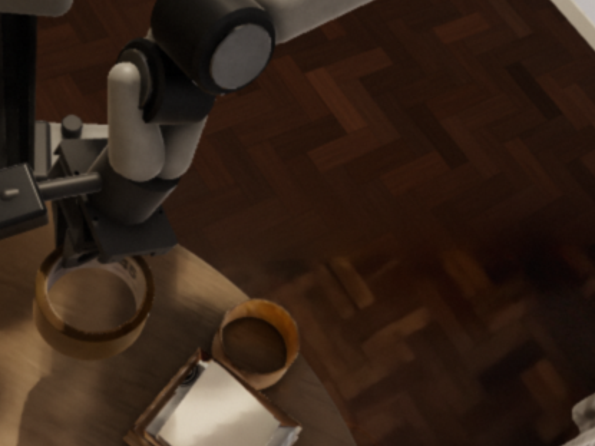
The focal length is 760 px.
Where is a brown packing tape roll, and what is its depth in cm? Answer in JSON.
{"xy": [142, 276], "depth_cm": 62.8}
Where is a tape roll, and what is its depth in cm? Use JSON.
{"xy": [265, 309], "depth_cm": 76.8}
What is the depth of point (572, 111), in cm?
228.0
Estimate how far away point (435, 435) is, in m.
1.619
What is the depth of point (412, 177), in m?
1.953
